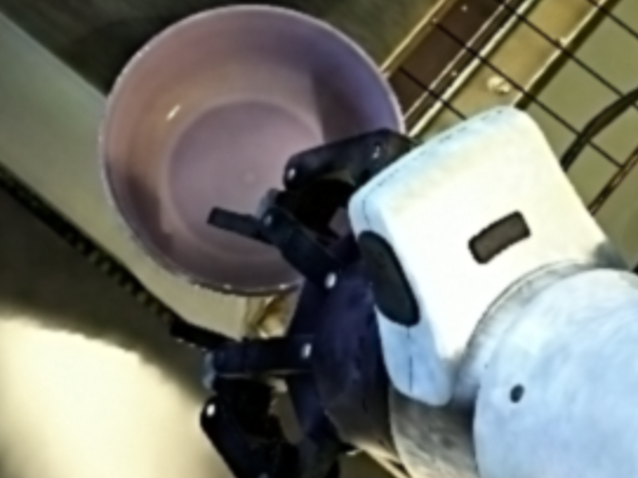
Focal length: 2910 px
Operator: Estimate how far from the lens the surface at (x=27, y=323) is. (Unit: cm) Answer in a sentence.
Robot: That's 138.3 cm.
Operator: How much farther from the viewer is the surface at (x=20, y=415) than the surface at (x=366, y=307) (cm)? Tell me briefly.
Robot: Something like 43.1 cm.
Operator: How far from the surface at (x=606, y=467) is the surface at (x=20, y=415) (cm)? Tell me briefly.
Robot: Close to 59.4 cm.
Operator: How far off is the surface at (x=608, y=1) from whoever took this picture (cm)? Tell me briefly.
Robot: About 137.7 cm.
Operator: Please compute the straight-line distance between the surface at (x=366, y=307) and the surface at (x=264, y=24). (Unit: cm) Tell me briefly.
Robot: Looks like 21.9 cm.
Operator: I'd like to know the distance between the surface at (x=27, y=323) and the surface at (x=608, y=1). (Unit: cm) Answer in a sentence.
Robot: I'd say 31.6 cm.
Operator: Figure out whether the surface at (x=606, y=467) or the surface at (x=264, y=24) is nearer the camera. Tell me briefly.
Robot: the surface at (x=606, y=467)
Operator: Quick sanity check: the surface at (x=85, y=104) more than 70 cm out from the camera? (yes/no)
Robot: yes
